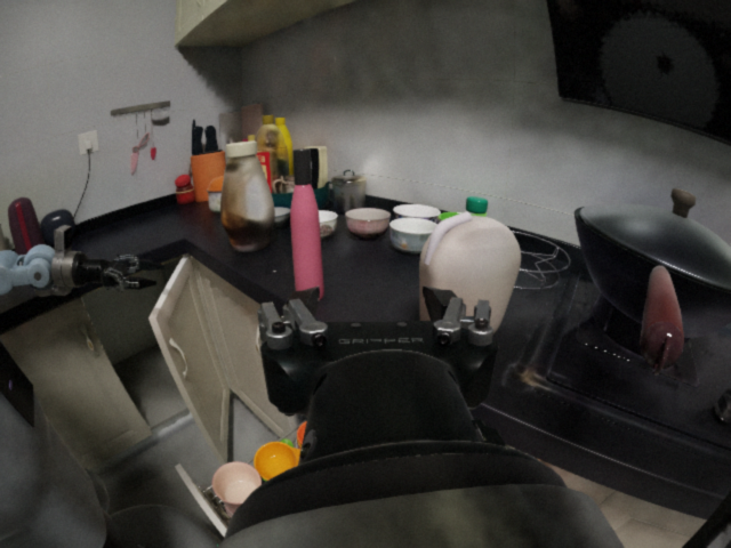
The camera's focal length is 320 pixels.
Q: I'm trying to figure out if the wok at (x=663, y=290) or the spot at (x=127, y=34) is closer to the camera. Which?
A) the wok at (x=663, y=290)
B) the spot at (x=127, y=34)
A: A) the wok at (x=663, y=290)
Q: I'm trying to figure out if the lidded cylindrical container at (x=345, y=199) or the cream cabinet door at (x=198, y=389) is closer to the camera. Which?
A) the lidded cylindrical container
B) the cream cabinet door
A: B) the cream cabinet door
Q: I'm trying to figure out if the bottle at (x=249, y=182) or the spot at (x=134, y=198) is closer to the camera. Which?
A) the spot at (x=134, y=198)
B) the bottle at (x=249, y=182)
A: B) the bottle at (x=249, y=182)
Q: I'm trying to figure out if the spot at (x=227, y=171) or the spot at (x=281, y=35) is closer to the camera. Which?
A) the spot at (x=227, y=171)
B) the spot at (x=281, y=35)
A: A) the spot at (x=227, y=171)
